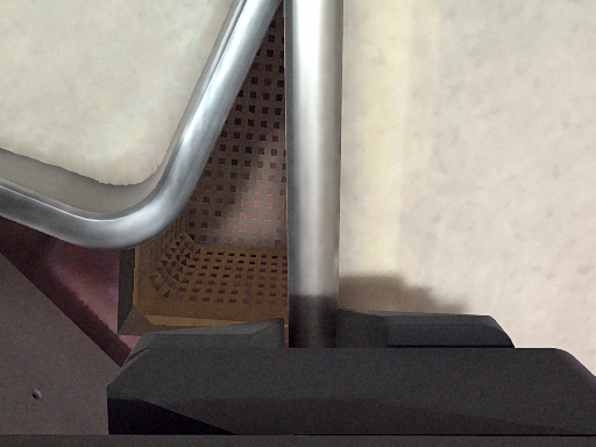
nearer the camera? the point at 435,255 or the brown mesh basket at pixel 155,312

point at 435,255

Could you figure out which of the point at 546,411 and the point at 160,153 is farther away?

point at 160,153

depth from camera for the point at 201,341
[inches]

3.3

